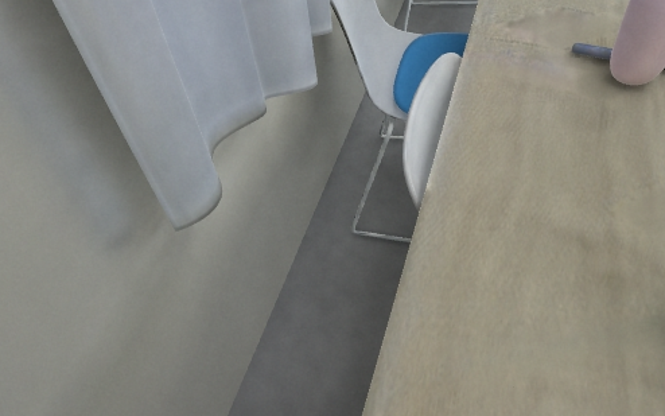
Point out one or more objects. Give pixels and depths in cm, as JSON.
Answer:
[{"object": "pink vase", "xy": [661, 14], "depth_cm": 62.6}, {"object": "chair", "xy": [385, 78], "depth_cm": 132.5}]

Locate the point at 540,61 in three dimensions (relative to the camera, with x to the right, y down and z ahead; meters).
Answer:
(0.327, -0.232, 0.784)

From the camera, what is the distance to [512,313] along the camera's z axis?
508mm

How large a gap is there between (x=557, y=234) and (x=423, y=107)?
0.930ft

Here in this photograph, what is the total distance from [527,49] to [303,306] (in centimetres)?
89.4

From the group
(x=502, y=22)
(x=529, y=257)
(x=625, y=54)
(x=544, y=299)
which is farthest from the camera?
(x=502, y=22)

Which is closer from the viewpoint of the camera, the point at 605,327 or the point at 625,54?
the point at 605,327

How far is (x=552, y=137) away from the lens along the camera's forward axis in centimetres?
66.9

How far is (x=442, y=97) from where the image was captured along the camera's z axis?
804 millimetres

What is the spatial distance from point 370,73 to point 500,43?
0.511 meters

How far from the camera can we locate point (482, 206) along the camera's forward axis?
0.602 meters

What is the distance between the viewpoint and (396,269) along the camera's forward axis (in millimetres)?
1449

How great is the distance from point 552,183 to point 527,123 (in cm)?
11.7

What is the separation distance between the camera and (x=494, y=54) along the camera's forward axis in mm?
809

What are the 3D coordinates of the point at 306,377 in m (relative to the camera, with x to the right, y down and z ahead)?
(-0.069, 0.441, 1.256)

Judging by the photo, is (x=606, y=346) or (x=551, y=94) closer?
(x=606, y=346)

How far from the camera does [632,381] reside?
1.499 ft

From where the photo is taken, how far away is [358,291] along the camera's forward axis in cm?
141.1
